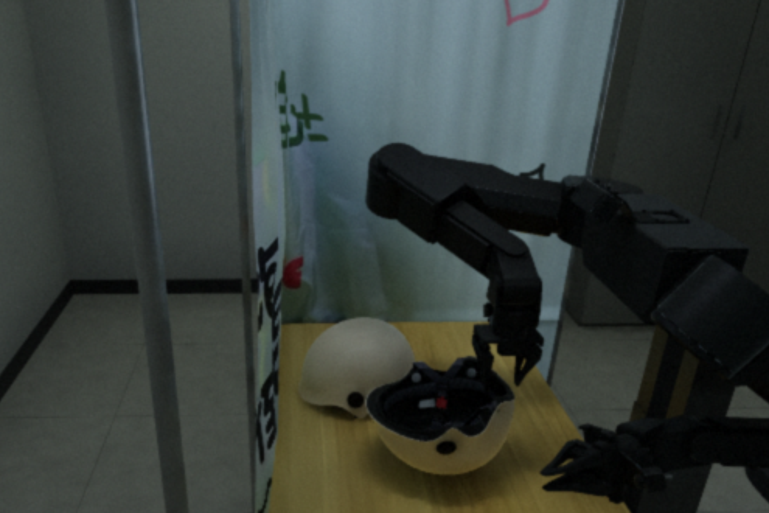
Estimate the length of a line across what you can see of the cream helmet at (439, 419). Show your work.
Physical size ≈ 24.2 cm
Endpoints: (391, 451), (503, 378)
Apparent size = √((503 - 391)² + (451 - 378)²) = 134 px
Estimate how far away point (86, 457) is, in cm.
244.2
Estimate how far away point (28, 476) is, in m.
2.348
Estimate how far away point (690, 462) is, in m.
0.959
